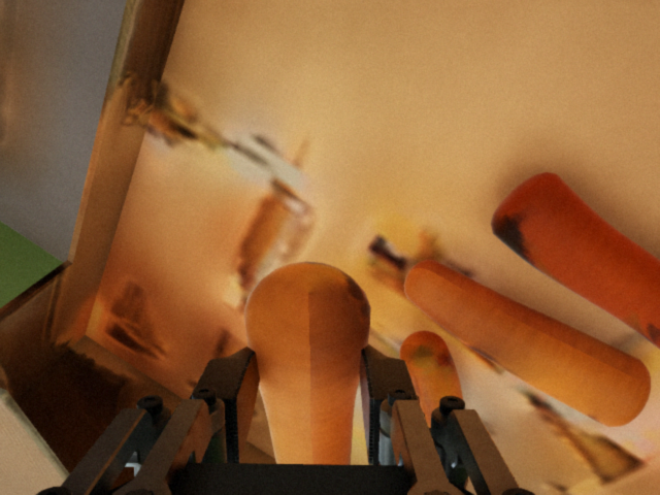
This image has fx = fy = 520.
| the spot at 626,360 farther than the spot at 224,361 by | 3.9 inches |
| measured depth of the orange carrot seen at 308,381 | 6.9 inches |
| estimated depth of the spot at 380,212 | 11.0 inches |
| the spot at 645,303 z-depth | 8.9 inches |
